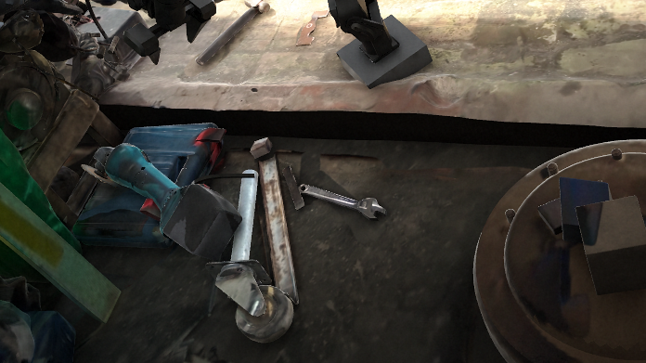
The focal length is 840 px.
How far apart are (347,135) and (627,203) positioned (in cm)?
69.3

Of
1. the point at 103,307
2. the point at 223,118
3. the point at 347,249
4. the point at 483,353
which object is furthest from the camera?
the point at 223,118

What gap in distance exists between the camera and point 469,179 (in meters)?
1.52

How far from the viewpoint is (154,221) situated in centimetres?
165.9

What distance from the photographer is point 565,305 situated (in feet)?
3.83

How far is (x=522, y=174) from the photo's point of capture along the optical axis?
4.870 ft

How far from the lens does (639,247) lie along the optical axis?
1067 millimetres

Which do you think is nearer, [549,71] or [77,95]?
[549,71]

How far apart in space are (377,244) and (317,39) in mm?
570

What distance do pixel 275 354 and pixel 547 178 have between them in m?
0.55

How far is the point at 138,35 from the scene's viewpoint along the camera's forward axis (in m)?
1.55

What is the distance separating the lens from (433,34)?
1.74 m

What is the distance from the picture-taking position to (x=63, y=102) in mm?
1836

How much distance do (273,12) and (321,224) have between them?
646mm

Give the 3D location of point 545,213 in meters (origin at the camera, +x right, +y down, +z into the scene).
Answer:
(0.331, 0.047, 1.252)

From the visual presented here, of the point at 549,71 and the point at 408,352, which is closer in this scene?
the point at 408,352

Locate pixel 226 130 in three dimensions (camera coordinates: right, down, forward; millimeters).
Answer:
(-203, -107, 1752)
